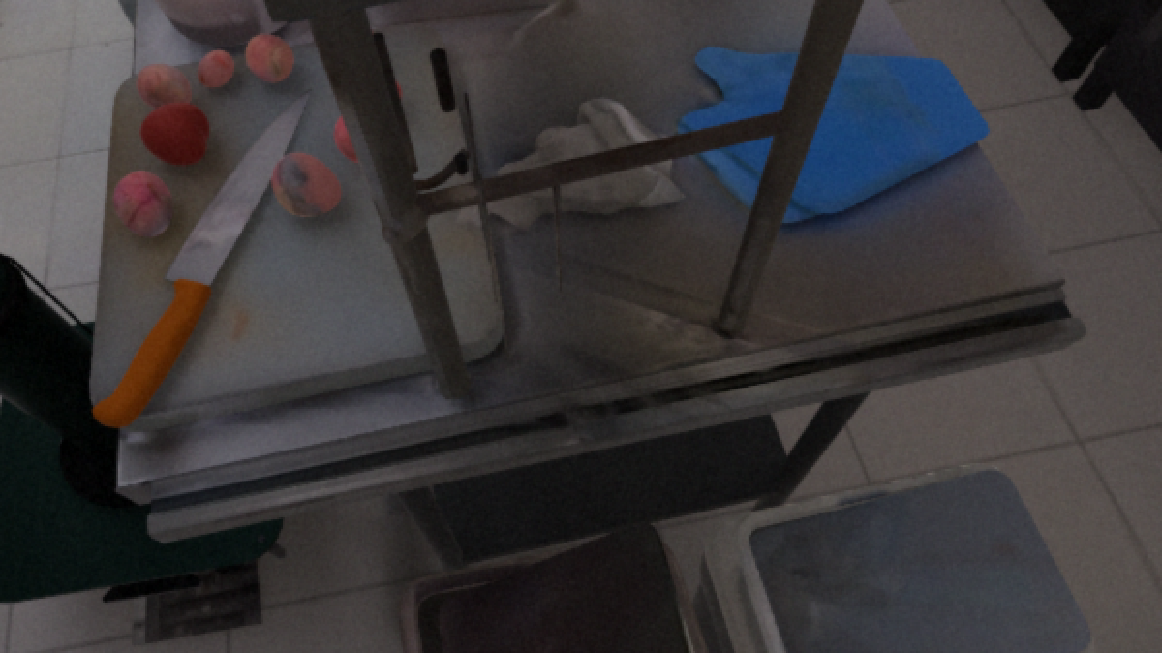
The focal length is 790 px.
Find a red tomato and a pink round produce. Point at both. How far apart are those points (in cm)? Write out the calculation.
Red tomato: at (169, 126), depth ≈ 70.7 cm
Pink round produce: at (308, 192), depth ≈ 67.8 cm
Gap in the image plane ≈ 14.8 cm
Depth gap = 70.7 - 67.8 = 2.9 cm
Distance = √(gap in the image plane² + depth gap²) = √(14.8² + 2.9²) = 15.1 cm
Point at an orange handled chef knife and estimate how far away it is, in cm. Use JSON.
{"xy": [219, 243], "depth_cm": 69.4}
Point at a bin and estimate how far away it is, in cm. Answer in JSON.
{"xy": [928, 568], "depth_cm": 79.8}
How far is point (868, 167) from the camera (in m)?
0.716
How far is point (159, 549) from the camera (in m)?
1.249
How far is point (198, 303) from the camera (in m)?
0.658
